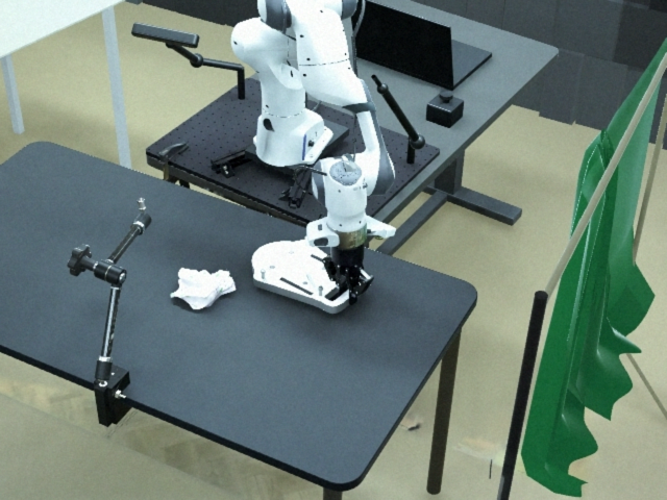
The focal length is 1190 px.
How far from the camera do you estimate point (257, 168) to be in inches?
123.19

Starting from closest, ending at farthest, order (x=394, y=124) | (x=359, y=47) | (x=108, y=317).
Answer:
(x=108, y=317) < (x=394, y=124) < (x=359, y=47)

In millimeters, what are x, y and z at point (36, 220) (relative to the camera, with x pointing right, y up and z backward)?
(-735, 74, -2943)

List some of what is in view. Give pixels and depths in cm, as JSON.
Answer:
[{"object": "white cloth", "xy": [195, 290], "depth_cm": 270.1}, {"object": "laptop", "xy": [402, 33], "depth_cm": 342.7}, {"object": "white board", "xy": [289, 259], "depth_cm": 280.4}]

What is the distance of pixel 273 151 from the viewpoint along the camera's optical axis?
305.0 cm

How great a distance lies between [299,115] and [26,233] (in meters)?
0.737

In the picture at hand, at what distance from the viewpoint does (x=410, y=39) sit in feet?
11.237

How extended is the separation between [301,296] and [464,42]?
1352mm

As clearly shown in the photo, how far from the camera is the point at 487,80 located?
353.8cm

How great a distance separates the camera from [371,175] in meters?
2.579

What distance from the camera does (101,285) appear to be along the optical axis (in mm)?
2753

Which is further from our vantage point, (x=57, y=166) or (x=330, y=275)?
(x=57, y=166)

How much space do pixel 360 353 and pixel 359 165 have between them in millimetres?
411

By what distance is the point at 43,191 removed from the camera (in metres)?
3.039

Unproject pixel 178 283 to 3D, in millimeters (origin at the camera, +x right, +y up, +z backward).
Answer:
(-360, -79, -2765)

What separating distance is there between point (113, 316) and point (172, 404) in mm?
222

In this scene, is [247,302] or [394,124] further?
[394,124]

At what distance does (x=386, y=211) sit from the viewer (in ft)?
9.897
